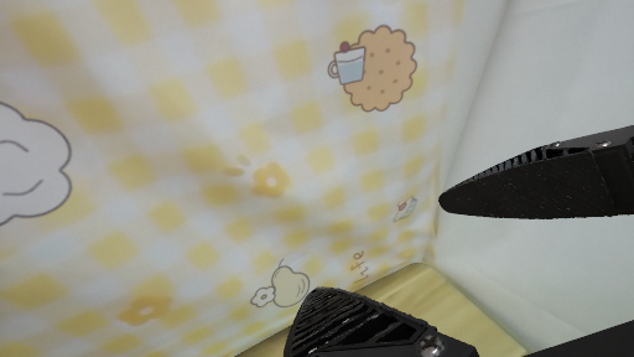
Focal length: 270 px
(1) depth from camera for the point at (x=213, y=282)
A: 12 cm
B: 25 cm
C: 49 cm
D: 96 cm
Solution: B
(2) What's the length of the vector from the point at (x=332, y=174) to the point at (x=173, y=277)?
A: 4 cm
B: 16 cm
C: 8 cm
D: 2 cm
Solution: B
(3) Check which of the point at (x=199, y=144) and the point at (x=445, y=356) is farther from the camera.
A: the point at (x=445, y=356)
B: the point at (x=199, y=144)
Solution: B
(4) Is the point at (x=255, y=156) less than 10 cm from the camera?
A: Yes
B: No
Solution: B
(5) Estimate depth: the point at (x=173, y=277).
A: 22 cm
B: 50 cm
C: 33 cm
Solution: A
